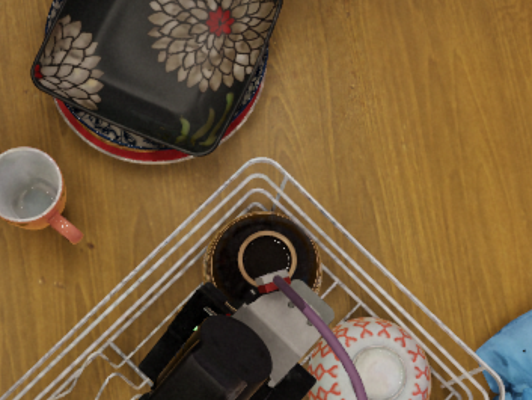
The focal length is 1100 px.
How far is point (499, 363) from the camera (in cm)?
104.6
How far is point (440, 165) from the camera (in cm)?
111.3
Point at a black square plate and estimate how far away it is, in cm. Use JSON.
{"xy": [208, 24], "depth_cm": 108.1}
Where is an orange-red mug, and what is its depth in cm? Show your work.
Pixel: (26, 183)
Edge pixels: (26, 229), (49, 155)
Size in pixels = √((49 − 26)² + (229 − 155)²) = 77 px
Real size ≈ 6.9 cm
Depth = focal length × real size / size in pixels = 1100 × 6.9 / 77 = 98.6 cm
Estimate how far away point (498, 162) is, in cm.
111.9
